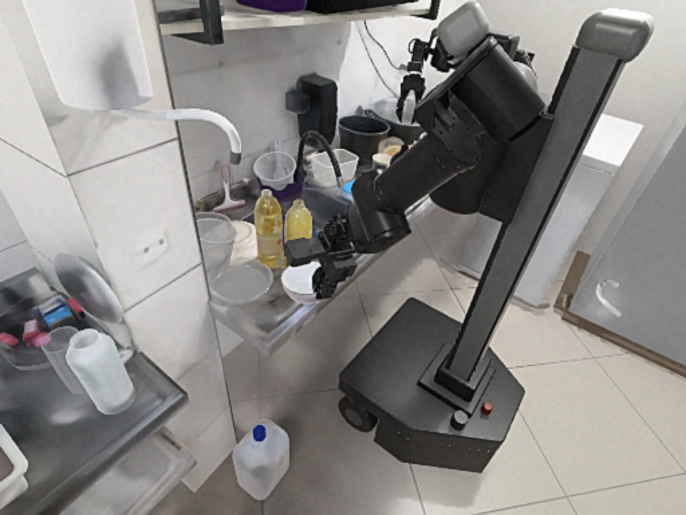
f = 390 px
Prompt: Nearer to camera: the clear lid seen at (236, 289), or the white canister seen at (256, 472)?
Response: The clear lid.

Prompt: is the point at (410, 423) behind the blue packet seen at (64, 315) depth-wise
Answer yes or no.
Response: Yes.

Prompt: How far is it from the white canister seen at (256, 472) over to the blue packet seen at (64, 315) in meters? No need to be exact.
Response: Approx. 0.8 m.

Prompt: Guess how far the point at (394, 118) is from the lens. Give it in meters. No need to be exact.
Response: Approx. 2.0 m.

